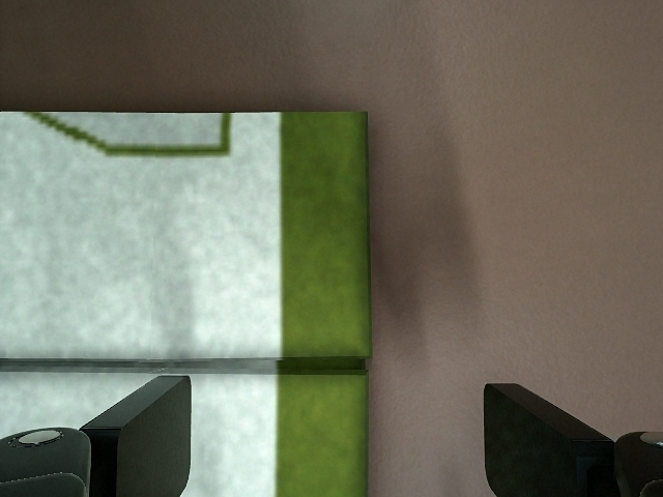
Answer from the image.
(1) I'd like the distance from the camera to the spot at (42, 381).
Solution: 13 cm
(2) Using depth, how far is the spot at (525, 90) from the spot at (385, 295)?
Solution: 8 cm
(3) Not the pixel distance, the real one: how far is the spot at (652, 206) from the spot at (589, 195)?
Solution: 2 cm
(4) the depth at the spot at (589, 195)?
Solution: 15 cm
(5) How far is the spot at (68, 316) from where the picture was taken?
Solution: 13 cm
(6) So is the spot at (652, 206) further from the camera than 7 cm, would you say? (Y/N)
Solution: Y
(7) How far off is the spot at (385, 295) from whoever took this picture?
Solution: 14 cm
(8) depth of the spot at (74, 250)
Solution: 14 cm
